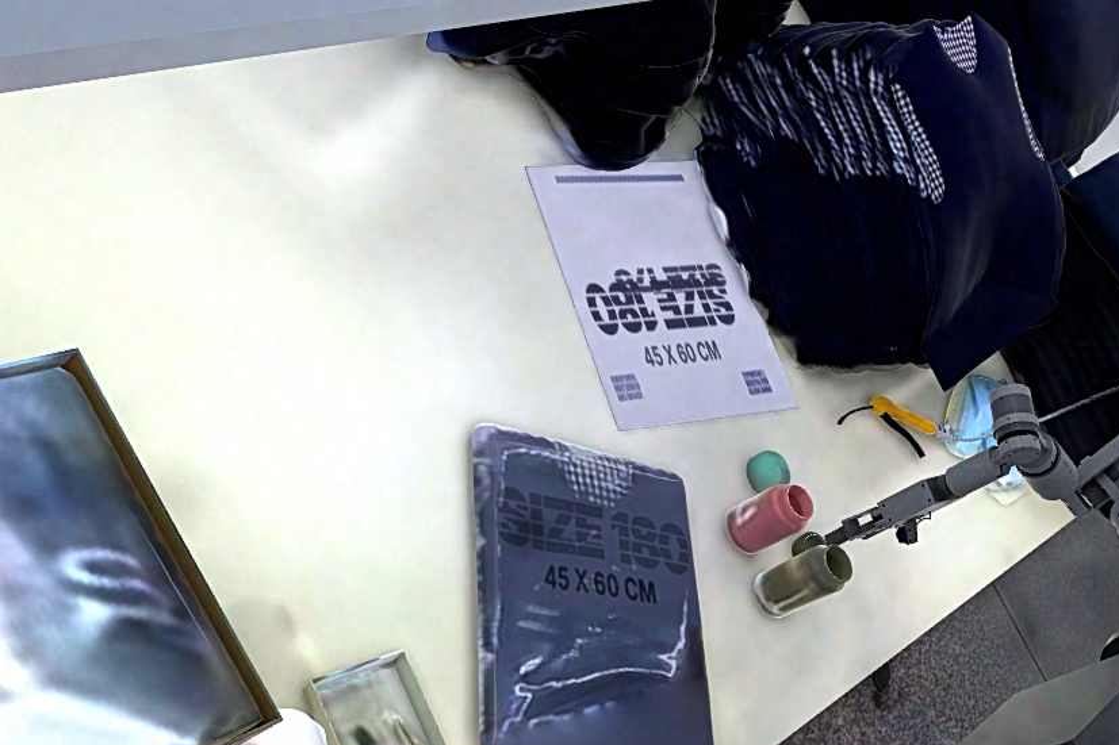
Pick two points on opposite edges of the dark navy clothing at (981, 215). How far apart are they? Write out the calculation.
Real size ≈ 56.9 cm
Opposite edges: (959, 23), (997, 351)
Size in the image = √((997 − 959)² + (351 − 23)²) = 330 px
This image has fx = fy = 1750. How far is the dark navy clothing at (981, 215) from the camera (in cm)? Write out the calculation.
Depth = focal length × real size ÷ size in the image = 1750 × 56.9 ÷ 330 = 301.7 cm
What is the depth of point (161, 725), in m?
1.631
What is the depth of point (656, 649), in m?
2.400
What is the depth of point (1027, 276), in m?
3.200
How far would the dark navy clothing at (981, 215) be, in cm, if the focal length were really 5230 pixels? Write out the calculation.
Depth = focal length × real size ÷ size in the image = 5230 × 56.9 ÷ 330 = 901.8 cm
